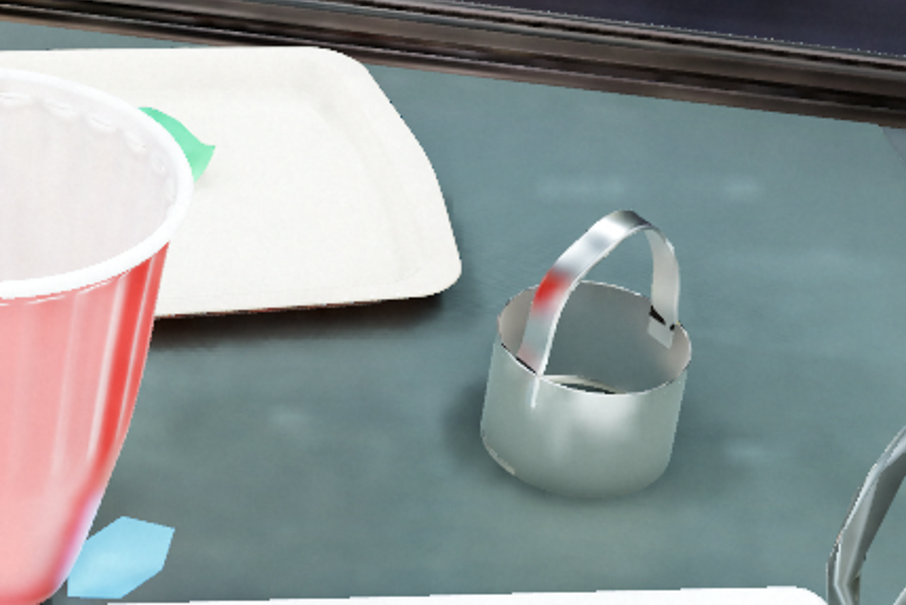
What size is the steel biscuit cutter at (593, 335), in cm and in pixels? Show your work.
Real size ≈ 8.0 cm
Endpoints: (569, 495), (613, 210)
Size in pixels = √((613 − 569)² + (495 − 210)²) = 288 px
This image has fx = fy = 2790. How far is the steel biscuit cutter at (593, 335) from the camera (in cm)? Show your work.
Depth = focal length × real size / size in pixels = 2790 × 8.0 / 288 = 77.5 cm
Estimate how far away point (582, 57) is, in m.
0.972
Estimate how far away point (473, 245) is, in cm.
87.7
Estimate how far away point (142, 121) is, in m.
0.690
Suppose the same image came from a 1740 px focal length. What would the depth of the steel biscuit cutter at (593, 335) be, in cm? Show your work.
Depth = focal length × real size / size in pixels = 1740 × 8.0 / 288 = 48.3 cm
